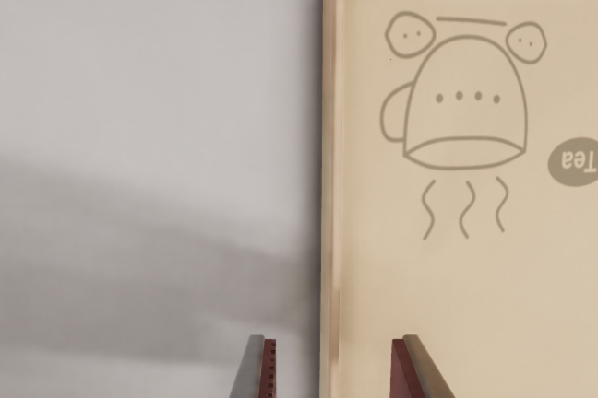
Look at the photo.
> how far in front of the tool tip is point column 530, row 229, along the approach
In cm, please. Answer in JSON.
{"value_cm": 6.6}
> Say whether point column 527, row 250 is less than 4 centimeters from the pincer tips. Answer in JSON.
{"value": false}
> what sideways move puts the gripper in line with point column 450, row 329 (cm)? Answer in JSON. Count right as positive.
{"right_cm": 4.4}
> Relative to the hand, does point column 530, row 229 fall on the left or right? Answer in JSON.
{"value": "right"}
